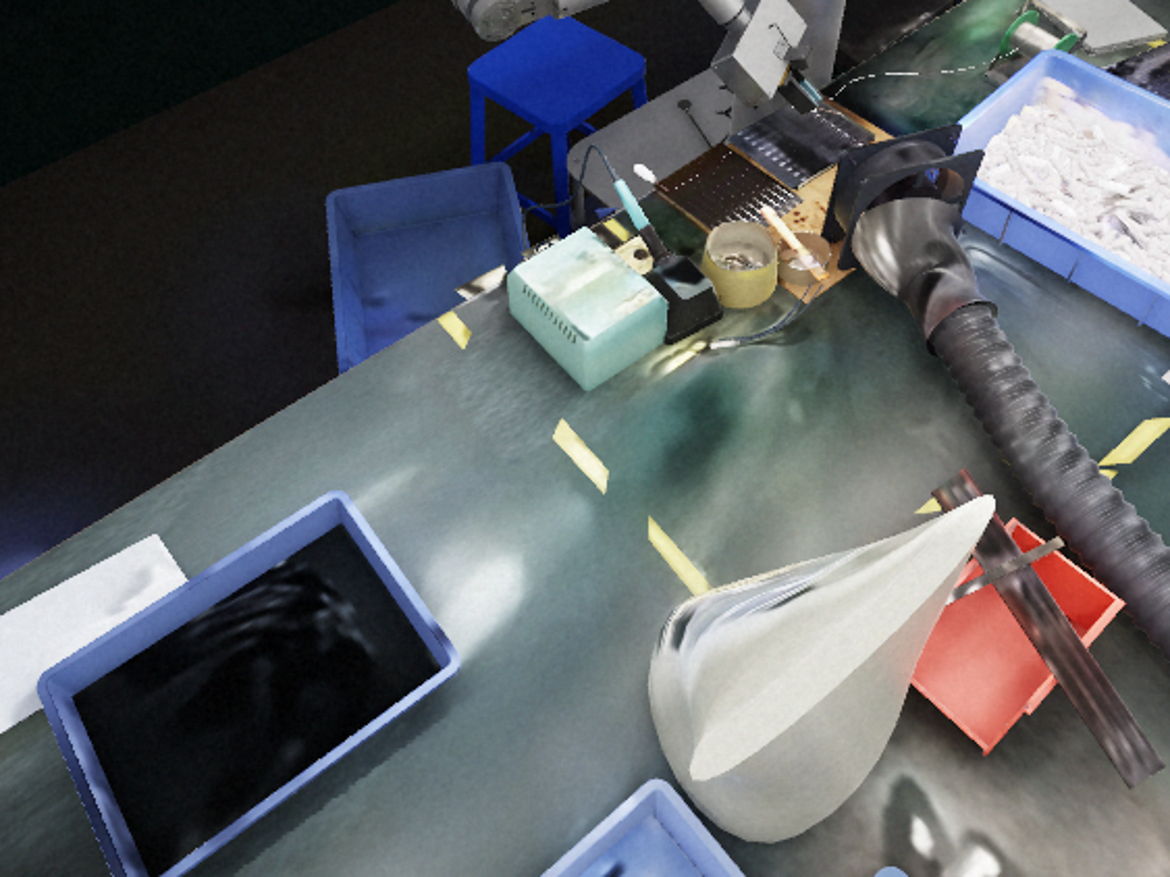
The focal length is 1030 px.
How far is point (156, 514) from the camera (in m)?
1.154
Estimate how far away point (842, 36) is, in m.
2.020
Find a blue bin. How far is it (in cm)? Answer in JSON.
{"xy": [1067, 80], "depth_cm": 144.9}
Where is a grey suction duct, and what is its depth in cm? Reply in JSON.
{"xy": [1054, 460], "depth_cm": 105.0}
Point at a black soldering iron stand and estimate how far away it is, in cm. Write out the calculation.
Location: (682, 323)
Opposite edges: (661, 259), (697, 332)
Size in the image = √((697 − 661)² + (332 − 259)²) = 81 px
True size ≈ 10.2 cm
Distance from the camera = focal length × true size ÷ size in the image = 1030 × 10.2 ÷ 81 = 129.7 cm
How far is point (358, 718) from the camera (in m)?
0.975
